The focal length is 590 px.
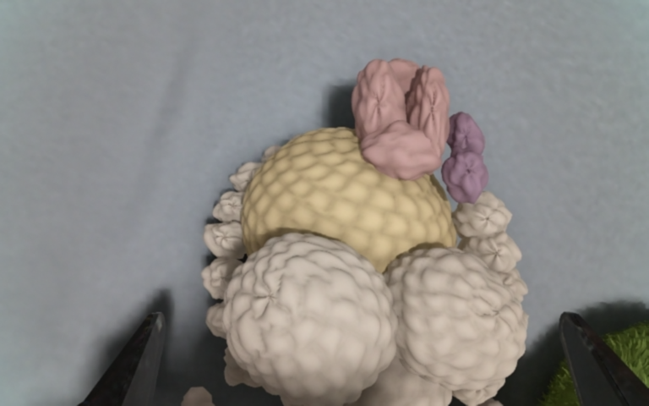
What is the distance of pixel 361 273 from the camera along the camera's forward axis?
10.6 centimetres

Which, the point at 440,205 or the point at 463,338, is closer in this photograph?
the point at 463,338

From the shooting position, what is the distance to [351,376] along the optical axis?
0.338 feet

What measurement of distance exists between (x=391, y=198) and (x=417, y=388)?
1.53 inches

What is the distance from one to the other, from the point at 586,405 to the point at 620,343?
35 millimetres

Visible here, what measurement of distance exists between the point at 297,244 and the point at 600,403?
0.070 m

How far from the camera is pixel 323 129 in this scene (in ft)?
0.460

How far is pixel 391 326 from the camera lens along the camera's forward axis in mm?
108

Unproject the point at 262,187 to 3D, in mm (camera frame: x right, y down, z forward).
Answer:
(-14, -4, 133)

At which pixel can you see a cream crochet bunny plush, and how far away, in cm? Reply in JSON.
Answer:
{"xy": [330, 314], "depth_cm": 10.0}

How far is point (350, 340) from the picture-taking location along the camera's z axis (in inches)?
3.96

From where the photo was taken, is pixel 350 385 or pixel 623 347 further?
pixel 623 347

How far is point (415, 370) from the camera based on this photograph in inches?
4.42

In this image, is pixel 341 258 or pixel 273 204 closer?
pixel 341 258

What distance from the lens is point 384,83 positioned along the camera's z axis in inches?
4.95

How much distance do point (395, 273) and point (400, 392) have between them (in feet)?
0.080

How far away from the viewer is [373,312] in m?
0.103

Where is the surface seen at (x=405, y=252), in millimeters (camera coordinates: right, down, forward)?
(17, 10, 122)
